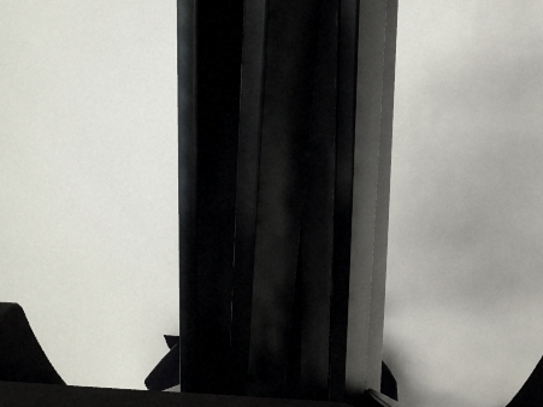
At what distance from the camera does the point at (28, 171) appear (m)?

0.502 m

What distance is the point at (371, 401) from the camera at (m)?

0.138 m

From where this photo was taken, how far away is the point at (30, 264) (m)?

0.560 m

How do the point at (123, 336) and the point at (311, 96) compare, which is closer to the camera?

The point at (311, 96)

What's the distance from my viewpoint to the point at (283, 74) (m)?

0.080 m

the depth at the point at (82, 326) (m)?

0.556 m

